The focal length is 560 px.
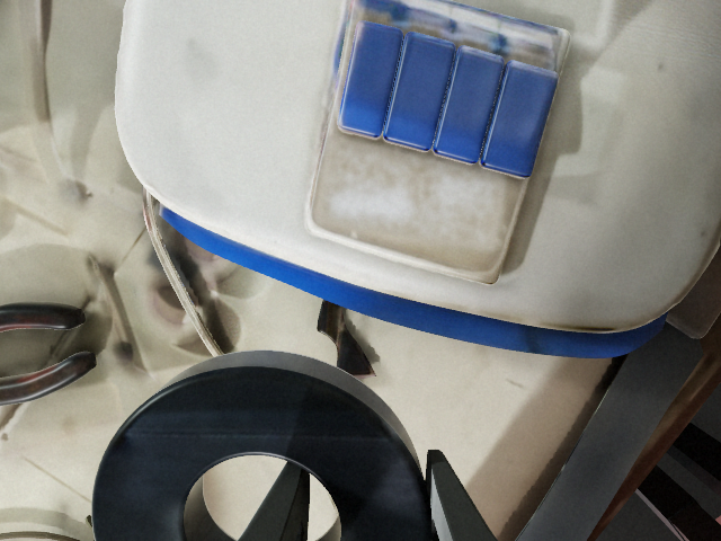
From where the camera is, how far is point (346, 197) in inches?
8.51

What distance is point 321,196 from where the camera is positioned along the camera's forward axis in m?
0.216

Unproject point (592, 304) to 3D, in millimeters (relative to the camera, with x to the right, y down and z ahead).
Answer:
(92, 14, 224)

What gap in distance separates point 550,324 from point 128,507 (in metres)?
0.170

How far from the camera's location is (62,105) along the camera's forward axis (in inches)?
10.77

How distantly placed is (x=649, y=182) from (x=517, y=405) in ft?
0.417

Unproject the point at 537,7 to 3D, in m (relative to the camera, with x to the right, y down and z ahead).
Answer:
(0.067, -0.099, 0.212)

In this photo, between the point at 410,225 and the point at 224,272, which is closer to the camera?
the point at 410,225

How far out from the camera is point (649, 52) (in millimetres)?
213

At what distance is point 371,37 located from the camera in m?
0.202

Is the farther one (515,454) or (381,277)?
(515,454)

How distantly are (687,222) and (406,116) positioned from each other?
0.118m

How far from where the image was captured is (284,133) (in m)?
0.218

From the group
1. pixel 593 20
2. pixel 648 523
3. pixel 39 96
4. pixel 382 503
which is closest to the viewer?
pixel 382 503

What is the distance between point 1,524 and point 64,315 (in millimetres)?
124

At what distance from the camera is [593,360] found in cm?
28.2

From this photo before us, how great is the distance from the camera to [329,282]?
0.793ft
